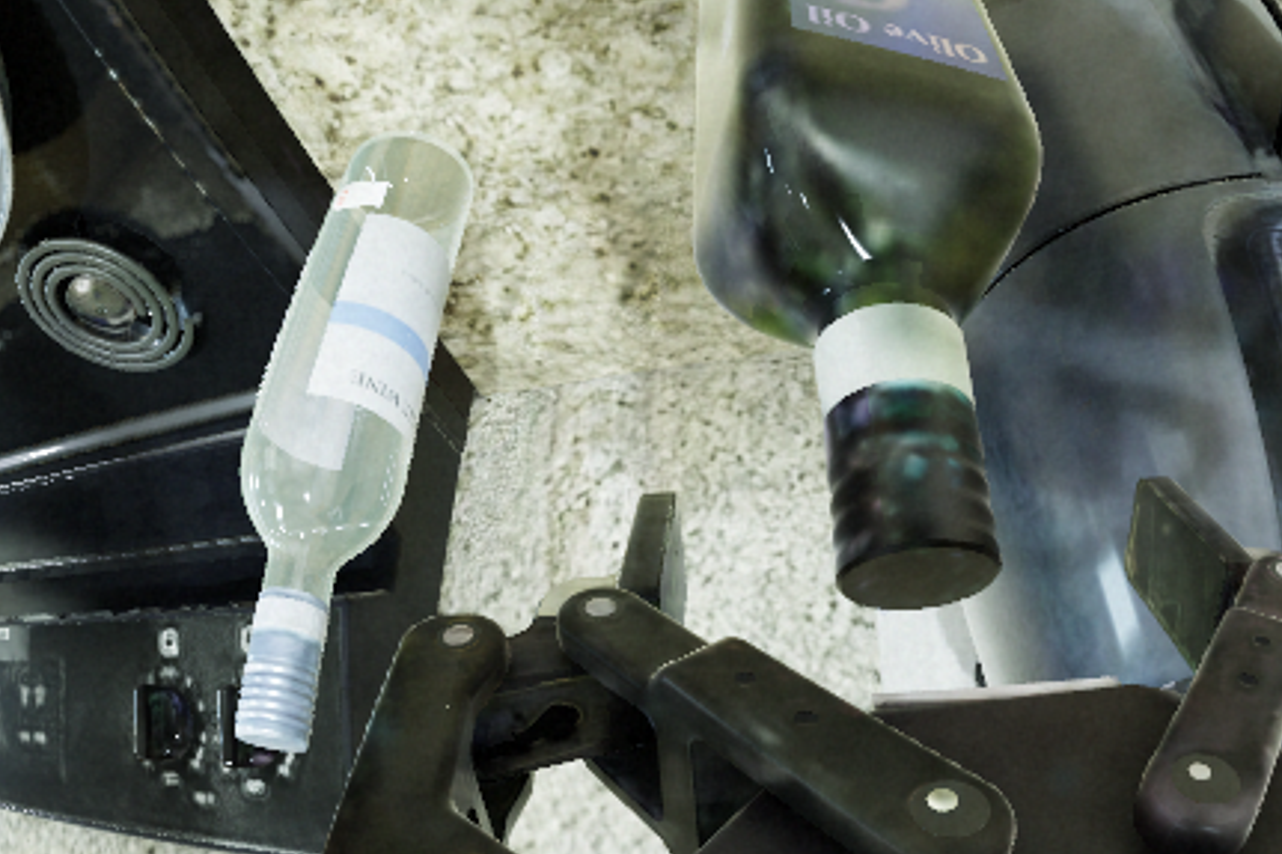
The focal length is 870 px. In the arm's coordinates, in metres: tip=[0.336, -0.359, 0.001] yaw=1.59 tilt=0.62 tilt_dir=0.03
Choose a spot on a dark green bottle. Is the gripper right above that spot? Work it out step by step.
Dark green bottle: at (828, 75)
Going straight down, the gripper lands at: (900, 462)
Offset right in the image ≈ -0.011 m
Offset up in the image ≈ 0.045 m
Image right, in the arm's axes = (cos(yaw), sin(yaw)) = (cos(1.59), sin(1.59)) = (-0.019, 1.000)
Image up, in the arm's axes = (-sin(yaw), cos(yaw)) = (-1.000, -0.019)
Move = offset right × image right + offset up × image up = -0.011 × (-0.019, 1.000) + 0.045 × (-1.000, -0.019) = (-0.045, -0.012) m
Goal = tip + move = (0.336, -0.359) + (-0.045, -0.012) = (0.291, -0.371) m
Distance to move = √((-0.045)² + (-0.012)²) = 0.047 m
Lined up (within 0.02 m)? 0.047 ≥ 0.02, so no
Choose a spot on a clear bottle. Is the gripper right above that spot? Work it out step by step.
Clear bottle: at (358, 349)
Going straight down, the gripper lands at: (900, 462)
Offset right in the image ≈ -0.192 m
Offset up in the image ≈ -0.106 m (measured parallel to the ground, though from here the point appears above the landing spot)
Image right, in the arm's axes = (cos(yaw), sin(yaw)) = (cos(1.59), sin(1.59)) = (-0.019, 1.000)
Image up, in the arm's axes = (-sin(yaw), cos(yaw)) = (-1.000, -0.019)
Move = offset right × image right + offset up × image up = -0.192 × (-0.019, 1.000) + (-0.106) × (-1.000, -0.019) = (0.110, -0.190) m
Goal = tip + move = (0.336, -0.359) + (0.110, -0.190) = (0.446, -0.549) m
Distance to move = √(0.110² + (-0.190)²) = 0.220 m
Lined up (within 0.02 m)? 0.220 ≥ 0.02, so no
